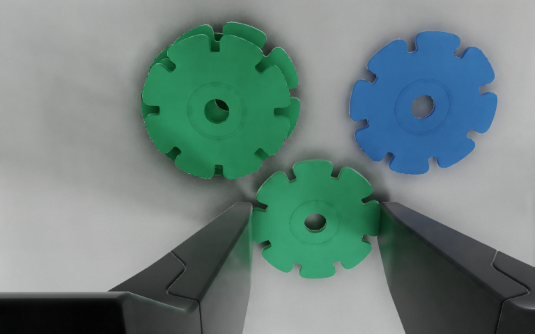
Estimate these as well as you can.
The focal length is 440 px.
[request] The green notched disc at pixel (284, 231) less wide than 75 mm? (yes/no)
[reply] yes
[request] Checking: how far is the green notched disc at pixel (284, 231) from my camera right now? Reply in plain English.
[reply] The depth of the green notched disc at pixel (284, 231) is 111 mm.
